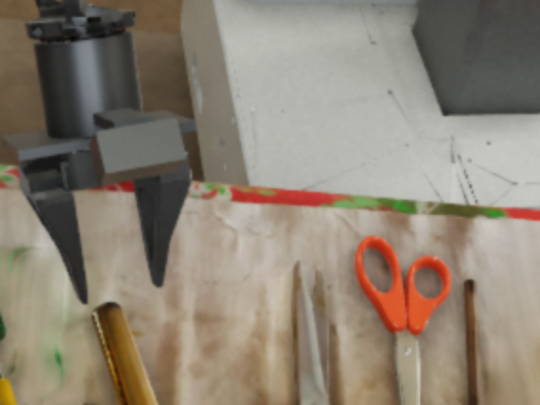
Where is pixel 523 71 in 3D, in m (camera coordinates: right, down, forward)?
(0.221, -0.114, 0.909)

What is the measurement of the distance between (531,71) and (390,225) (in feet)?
0.808

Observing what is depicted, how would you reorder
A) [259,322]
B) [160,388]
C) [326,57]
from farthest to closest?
[326,57] → [259,322] → [160,388]

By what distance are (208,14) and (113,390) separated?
49.6cm

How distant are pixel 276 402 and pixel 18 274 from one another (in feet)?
0.624

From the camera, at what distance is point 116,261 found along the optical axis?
0.701 meters

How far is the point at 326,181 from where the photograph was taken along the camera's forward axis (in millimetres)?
864

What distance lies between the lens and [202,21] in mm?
1066

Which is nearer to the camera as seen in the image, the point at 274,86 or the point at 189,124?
the point at 189,124

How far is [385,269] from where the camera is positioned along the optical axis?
0.730m

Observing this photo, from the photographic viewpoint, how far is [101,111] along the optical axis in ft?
1.876

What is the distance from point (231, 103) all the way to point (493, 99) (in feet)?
0.769

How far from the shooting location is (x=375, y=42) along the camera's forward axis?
98.5 centimetres

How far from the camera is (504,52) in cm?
88.6

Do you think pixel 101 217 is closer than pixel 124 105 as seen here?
No

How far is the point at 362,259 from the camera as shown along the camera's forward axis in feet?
2.354

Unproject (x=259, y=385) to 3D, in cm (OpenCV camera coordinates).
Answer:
(-0.7, 11.5, 65.6)
